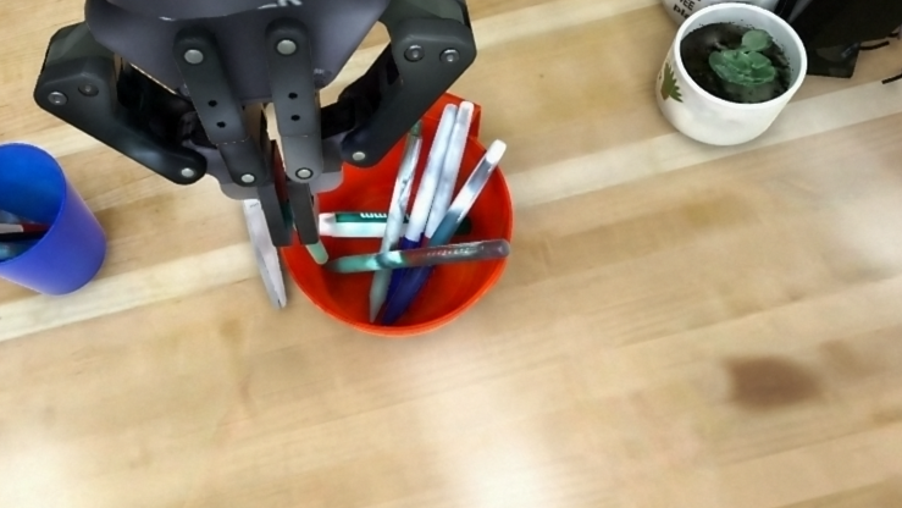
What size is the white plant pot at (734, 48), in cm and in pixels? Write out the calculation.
Physical span: about 9.5 cm
Edges: (698, 140), (763, 9)
Span in pixels = sqrt((763 - 698)^2 + (140 - 9)^2) = 146 px
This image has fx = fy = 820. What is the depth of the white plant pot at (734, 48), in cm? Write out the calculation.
Distance = focal length * physical span / span in pixels = 820 * 9.5 / 146 = 53.4 cm
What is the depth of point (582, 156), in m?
0.570
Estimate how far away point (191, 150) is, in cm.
25.7
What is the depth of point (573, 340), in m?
0.515
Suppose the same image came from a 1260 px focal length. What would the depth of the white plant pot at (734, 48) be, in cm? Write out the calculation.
Distance = focal length * physical span / span in pixels = 1260 * 9.5 / 146 = 82.0 cm
